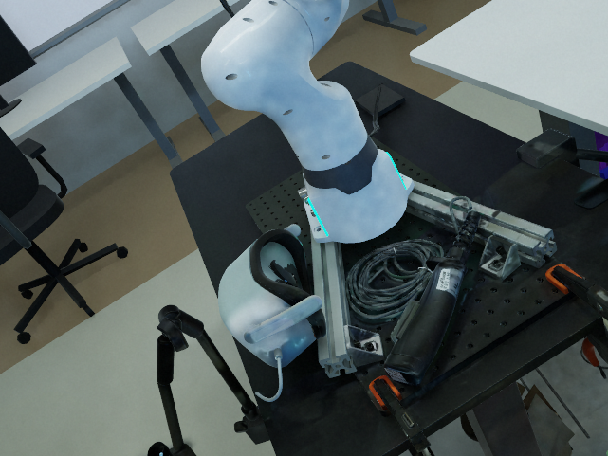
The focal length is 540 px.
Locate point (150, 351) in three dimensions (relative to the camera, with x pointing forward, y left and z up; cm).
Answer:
(208.2, 59.6, -47.5)

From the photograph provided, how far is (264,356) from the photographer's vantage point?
0.717 meters

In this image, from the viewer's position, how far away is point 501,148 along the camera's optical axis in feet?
3.209

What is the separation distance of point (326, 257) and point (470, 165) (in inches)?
12.56

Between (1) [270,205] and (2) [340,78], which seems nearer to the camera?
(1) [270,205]

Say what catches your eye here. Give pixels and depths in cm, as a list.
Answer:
- black cylinder [424,315]: 70.6 cm
- headset [292,317]: 68.4 cm

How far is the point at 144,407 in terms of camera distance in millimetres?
1882

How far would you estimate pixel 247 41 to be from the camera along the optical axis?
0.630m

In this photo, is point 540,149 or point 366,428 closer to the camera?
point 366,428

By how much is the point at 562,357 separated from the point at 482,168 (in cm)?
72.6

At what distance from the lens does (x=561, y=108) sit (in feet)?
3.256

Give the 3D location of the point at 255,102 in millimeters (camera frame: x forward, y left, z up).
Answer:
(663, 60, 155)

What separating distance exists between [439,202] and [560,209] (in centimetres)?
16.7

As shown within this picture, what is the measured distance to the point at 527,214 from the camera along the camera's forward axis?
2.760 feet

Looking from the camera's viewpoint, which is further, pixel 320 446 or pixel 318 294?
pixel 318 294

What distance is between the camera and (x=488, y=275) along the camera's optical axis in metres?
0.773

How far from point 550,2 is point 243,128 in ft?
2.642

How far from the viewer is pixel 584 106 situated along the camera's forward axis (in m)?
0.970
